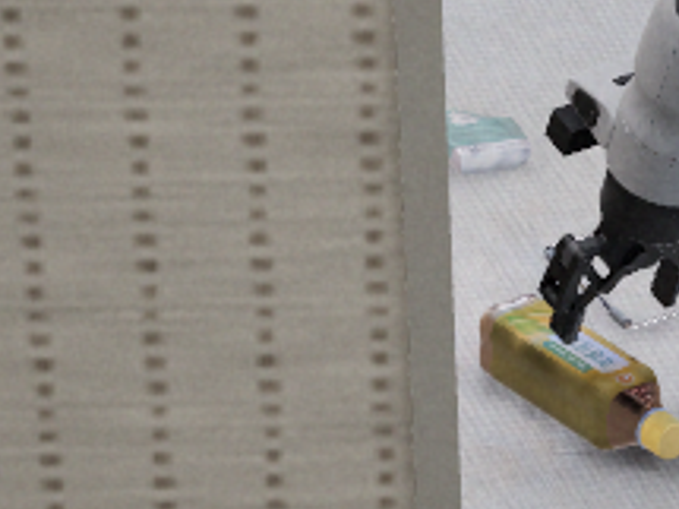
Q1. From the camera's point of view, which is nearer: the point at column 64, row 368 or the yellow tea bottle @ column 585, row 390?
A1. the point at column 64, row 368

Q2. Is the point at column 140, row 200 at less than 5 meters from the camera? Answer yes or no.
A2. yes

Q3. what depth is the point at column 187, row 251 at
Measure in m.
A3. 3.57 meters

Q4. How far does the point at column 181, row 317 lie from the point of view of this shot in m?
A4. 3.59 meters

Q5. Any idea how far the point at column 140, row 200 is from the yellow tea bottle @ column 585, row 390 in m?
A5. 0.80 meters

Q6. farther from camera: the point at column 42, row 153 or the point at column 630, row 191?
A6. the point at column 630, row 191

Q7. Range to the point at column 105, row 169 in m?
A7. 3.54 meters

